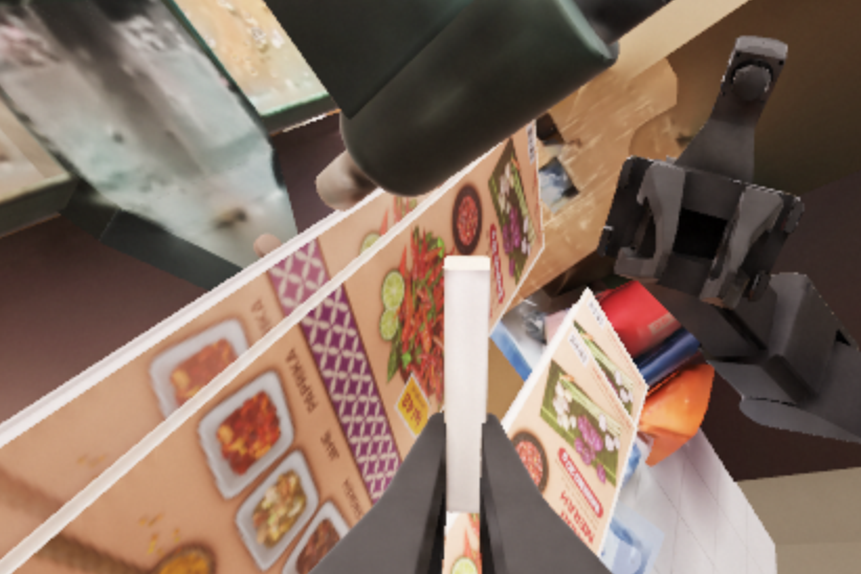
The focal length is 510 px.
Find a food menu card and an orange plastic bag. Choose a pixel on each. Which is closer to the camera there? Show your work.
Food menu card: at (619, 378), depth ≈ 50.4 cm
Orange plastic bag: at (660, 413), depth ≈ 184.2 cm
Comparison: 50.4 < 184.2
Closer: food menu card
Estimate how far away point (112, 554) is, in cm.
14.0
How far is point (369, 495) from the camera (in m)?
0.256
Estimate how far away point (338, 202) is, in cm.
18.6
